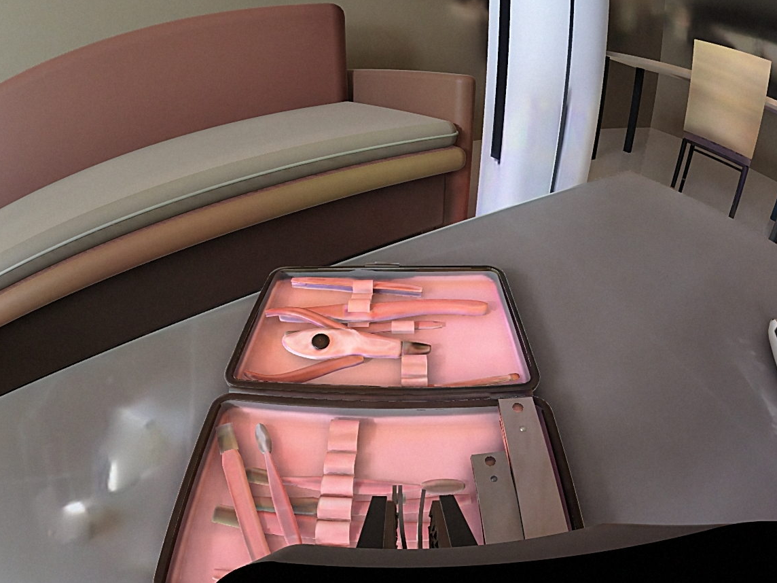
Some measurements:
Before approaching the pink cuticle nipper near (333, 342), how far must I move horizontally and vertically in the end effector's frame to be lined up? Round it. 4cm left; 5cm up
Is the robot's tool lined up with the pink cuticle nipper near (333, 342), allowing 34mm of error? nope
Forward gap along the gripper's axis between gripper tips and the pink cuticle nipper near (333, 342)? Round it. about 9cm
